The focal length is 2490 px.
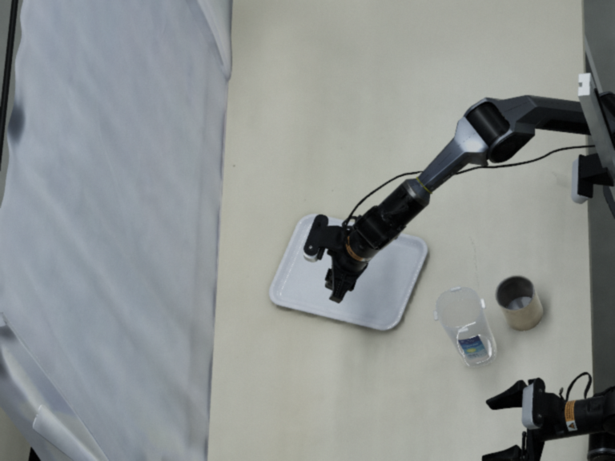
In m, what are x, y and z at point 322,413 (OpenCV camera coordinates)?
(0.026, 0.323, 4.395)

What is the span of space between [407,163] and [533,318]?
433mm

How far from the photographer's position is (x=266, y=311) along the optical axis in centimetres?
452.8

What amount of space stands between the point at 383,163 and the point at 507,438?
24.61 inches

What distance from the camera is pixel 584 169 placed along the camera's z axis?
3888 mm

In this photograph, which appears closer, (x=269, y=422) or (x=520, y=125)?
(x=520, y=125)

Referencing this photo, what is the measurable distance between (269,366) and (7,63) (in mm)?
973

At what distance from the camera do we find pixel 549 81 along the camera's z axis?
4.607 m

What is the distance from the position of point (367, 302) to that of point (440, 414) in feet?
0.886

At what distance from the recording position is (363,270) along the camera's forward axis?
431.1 centimetres

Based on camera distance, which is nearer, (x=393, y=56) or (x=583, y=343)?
(x=583, y=343)

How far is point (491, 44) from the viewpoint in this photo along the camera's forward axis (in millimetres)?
4682

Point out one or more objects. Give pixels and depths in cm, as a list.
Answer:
- metal cup (520, 299): 439.1 cm
- clear plastic jug (466, 337): 424.8 cm

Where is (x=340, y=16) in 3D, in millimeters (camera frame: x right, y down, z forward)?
(64, -414, 4807)

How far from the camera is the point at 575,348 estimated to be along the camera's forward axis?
14.188ft

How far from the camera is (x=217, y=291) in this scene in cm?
457.7

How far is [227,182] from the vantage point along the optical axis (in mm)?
4689

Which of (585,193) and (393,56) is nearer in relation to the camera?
(585,193)
